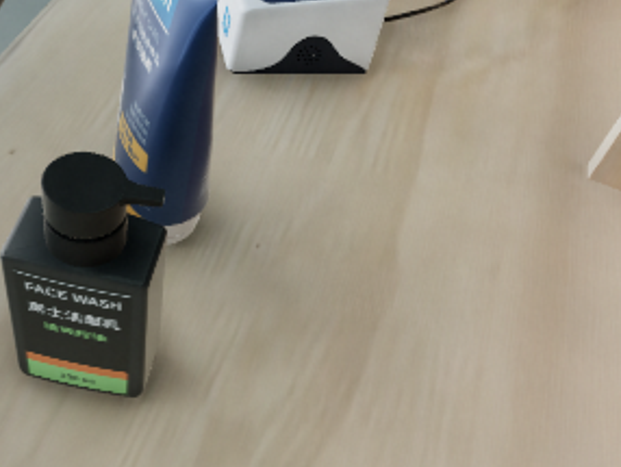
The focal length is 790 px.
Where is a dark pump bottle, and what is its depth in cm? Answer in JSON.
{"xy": [66, 274], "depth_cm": 31.8}
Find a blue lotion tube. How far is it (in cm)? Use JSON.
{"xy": [179, 135], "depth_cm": 37.5}
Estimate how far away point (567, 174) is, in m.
0.58
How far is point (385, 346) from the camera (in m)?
0.45
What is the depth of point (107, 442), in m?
0.38
